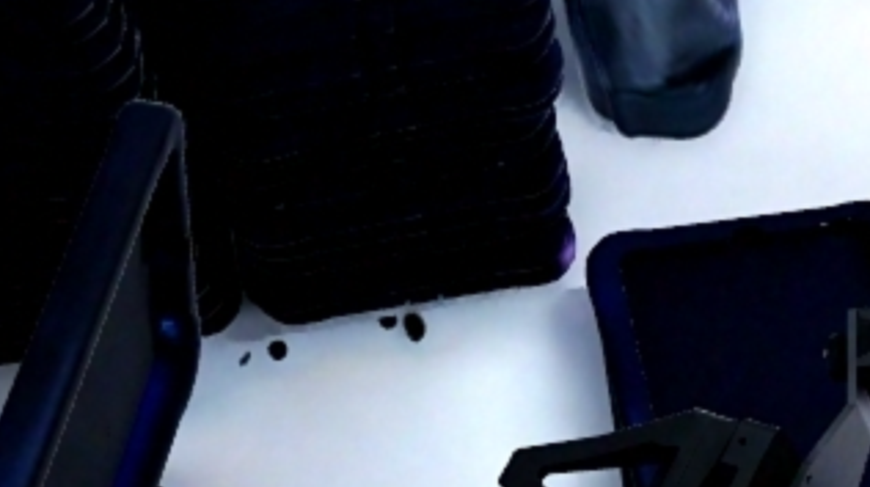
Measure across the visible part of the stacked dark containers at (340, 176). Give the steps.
Real size ≈ 15.8 cm
Opposite edges: (206, 166), (561, 195)
Size in pixels = √((561 − 206)² + (195 − 166)²) = 356 px
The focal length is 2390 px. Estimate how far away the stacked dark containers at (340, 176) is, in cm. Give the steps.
Distance = focal length × real size ÷ size in pixels = 2390 × 15.8 ÷ 356 = 106.1 cm
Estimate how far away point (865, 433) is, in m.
0.818
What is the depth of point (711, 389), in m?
1.042
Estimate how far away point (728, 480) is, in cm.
78.4
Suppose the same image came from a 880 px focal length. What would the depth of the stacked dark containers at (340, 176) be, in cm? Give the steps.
Distance = focal length × real size ÷ size in pixels = 880 × 15.8 ÷ 356 = 39.1 cm
